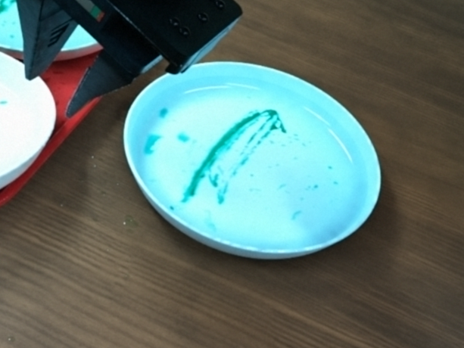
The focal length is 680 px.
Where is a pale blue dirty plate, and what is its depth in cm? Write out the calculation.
Location: (278, 141)
Endpoints: (126, 119), (375, 202)
Apparent size = sqrt((375 - 126)^2 + (202 - 119)^2) = 262 px
True size ≈ 18.5 cm
Distance = focal length * true size / apparent size = 680 * 18.5 / 262 = 48.0 cm
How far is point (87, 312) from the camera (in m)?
0.407
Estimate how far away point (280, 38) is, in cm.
62.3
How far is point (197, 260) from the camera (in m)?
0.444
